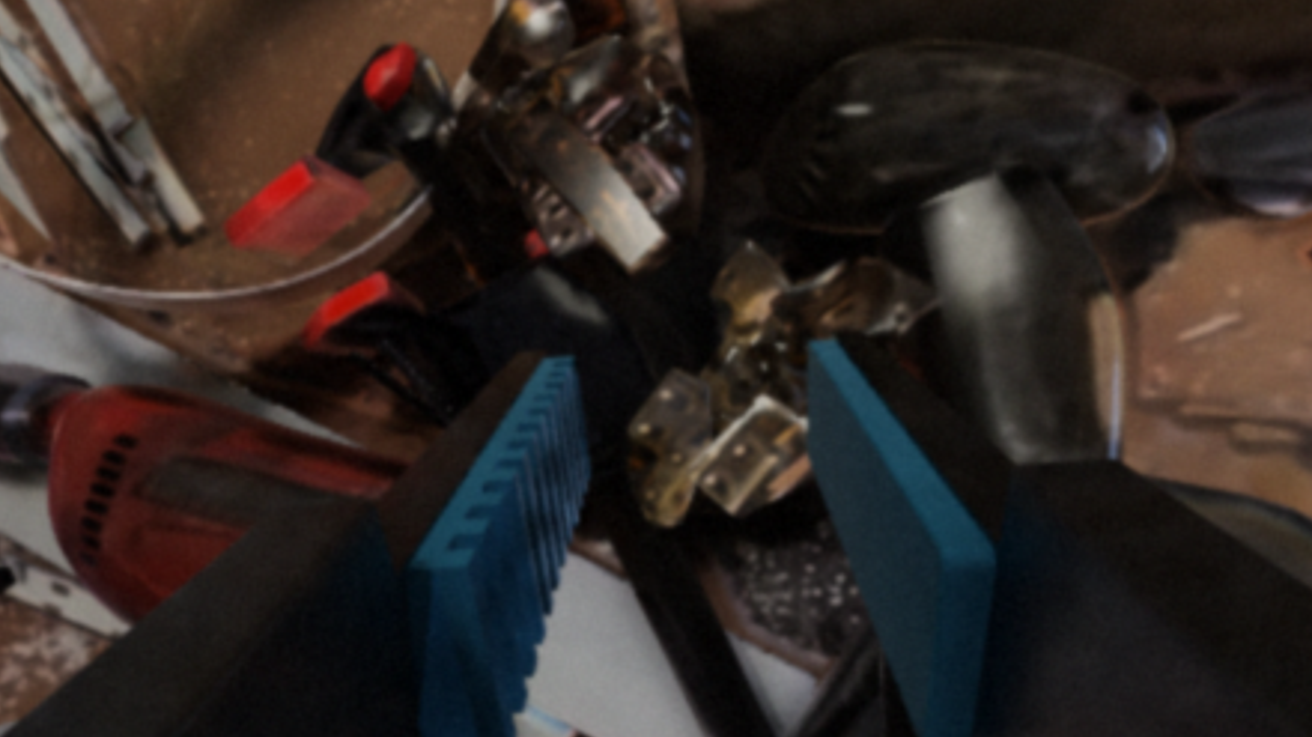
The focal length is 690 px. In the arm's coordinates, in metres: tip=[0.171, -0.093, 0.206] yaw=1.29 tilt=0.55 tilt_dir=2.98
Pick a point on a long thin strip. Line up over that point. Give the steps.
Long thin strip: pixel (76, 64)
Going straight down, the gripper lands at: (734, 489)
Offset right in the picture ≈ -0.294 m
Offset up in the picture ≈ 0.220 m
Picture right, in the arm's axes = (cos(yaw), sin(yaw)) = (cos(1.29), sin(1.29)) = (0.277, 0.961)
Picture up, in the arm's axes = (-sin(yaw), cos(yaw)) = (-0.961, 0.277)
Move = offset right × picture right + offset up × picture up = -0.294 × (0.277, 0.961) + 0.220 × (-0.961, 0.277) = (-0.293, -0.222) m
Goal = tip + move = (0.171, -0.093) + (-0.293, -0.222) = (-0.122, -0.315) m
Length of the move = √((-0.293)² + (-0.222)²) = 0.368 m
Lined up before moving (within 0.02 m)? 0.368 ≥ 0.02, so no
